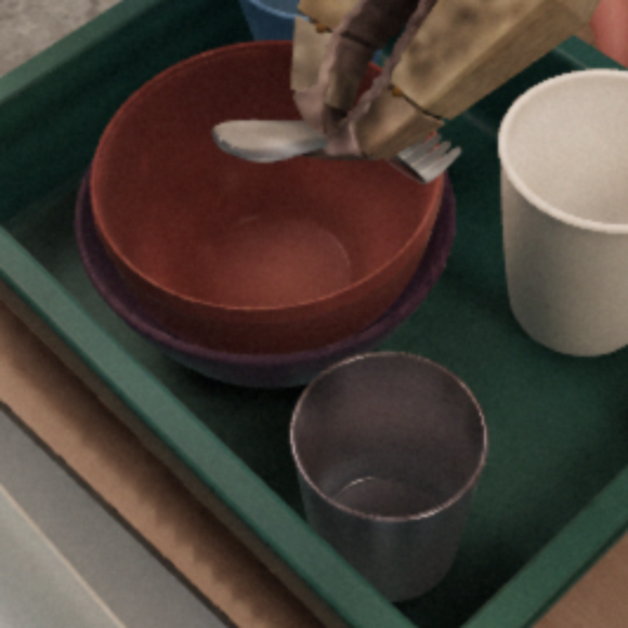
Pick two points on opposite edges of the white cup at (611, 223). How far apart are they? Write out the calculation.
Actual span ≈ 11.9 cm
Endpoints: (611, 71), (611, 351)
Apparent span = 351 - 71 = 280 px
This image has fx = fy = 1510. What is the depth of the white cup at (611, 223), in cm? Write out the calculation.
Distance from the camera = focal length · actual span / apparent span = 1510 · 11.9 / 280 = 64.2 cm
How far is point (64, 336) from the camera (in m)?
0.583
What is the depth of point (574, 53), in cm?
67.1
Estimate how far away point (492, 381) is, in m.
0.644
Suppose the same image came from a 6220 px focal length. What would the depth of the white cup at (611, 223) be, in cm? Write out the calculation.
Distance from the camera = focal length · actual span / apparent span = 6220 · 11.9 / 280 = 264.4 cm
